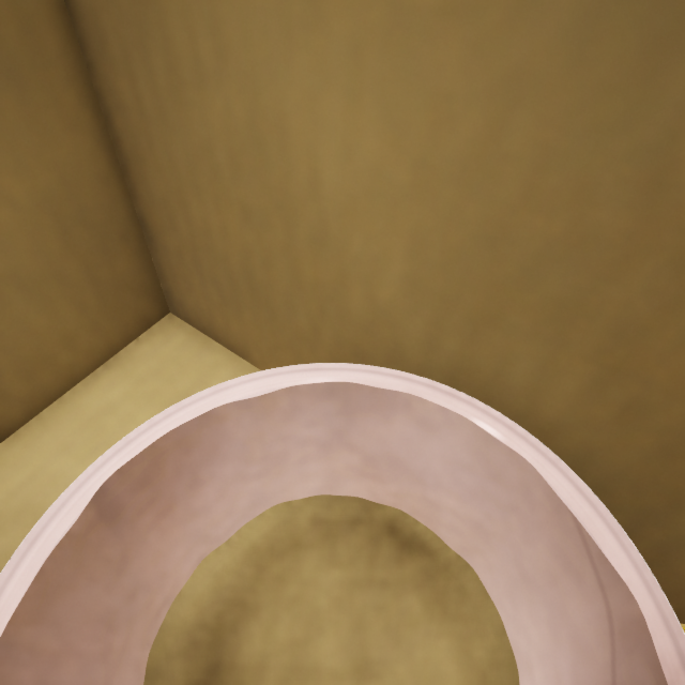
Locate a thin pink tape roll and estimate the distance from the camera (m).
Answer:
[568,589], 0.066 m

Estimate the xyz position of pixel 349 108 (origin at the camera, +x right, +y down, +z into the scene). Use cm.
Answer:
(0.1, -4.1, 7.5)

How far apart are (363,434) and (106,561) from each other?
4.8 cm

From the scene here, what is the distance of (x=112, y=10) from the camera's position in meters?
0.095

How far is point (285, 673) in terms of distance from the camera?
4.09 inches

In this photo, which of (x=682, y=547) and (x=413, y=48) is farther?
(x=682, y=547)

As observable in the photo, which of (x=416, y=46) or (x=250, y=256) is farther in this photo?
(x=250, y=256)

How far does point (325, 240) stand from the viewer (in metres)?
0.098

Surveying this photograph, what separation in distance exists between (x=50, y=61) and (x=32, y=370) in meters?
0.089

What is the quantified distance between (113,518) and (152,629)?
0.039 m

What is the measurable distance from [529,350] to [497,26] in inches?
2.08

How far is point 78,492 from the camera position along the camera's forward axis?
62 mm

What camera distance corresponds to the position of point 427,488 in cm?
9.3

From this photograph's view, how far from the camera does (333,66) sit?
7.3cm

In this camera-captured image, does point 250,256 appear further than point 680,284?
Yes

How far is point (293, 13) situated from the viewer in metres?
0.071

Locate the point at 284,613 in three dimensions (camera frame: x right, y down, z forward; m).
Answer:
(-0.015, 0.070, 0.112)

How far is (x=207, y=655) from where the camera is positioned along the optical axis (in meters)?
0.106
